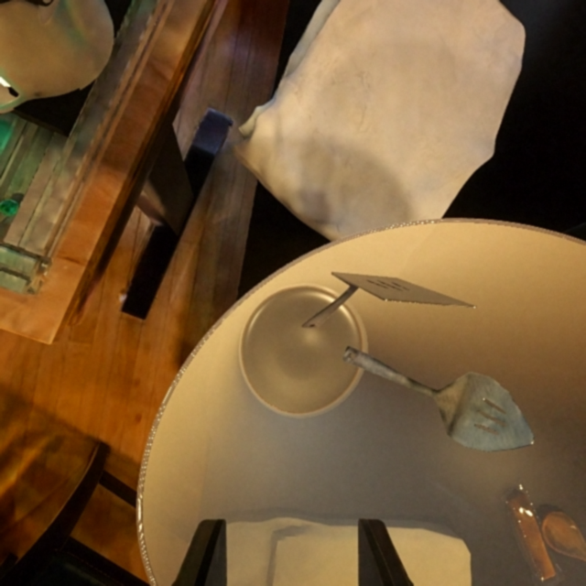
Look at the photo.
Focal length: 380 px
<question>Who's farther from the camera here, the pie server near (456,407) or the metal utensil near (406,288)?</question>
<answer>pie server</answer>
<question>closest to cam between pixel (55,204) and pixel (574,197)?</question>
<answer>pixel (55,204)</answer>
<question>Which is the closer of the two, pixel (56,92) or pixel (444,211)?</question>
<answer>pixel (56,92)</answer>
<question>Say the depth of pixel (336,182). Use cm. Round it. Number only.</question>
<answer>46</answer>
